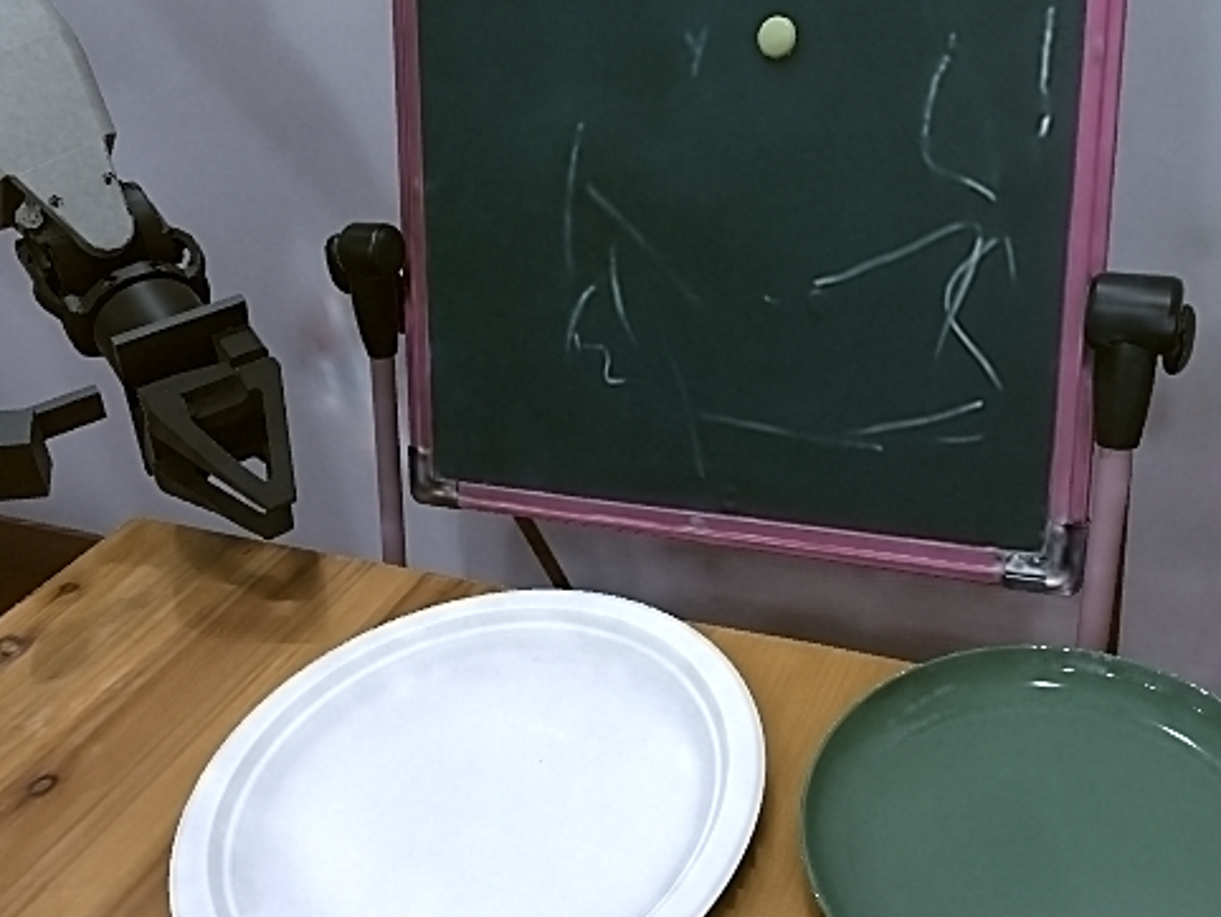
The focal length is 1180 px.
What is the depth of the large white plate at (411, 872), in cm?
44.1
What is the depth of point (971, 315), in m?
0.745
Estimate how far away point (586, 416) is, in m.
0.883
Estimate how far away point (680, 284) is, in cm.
83.1
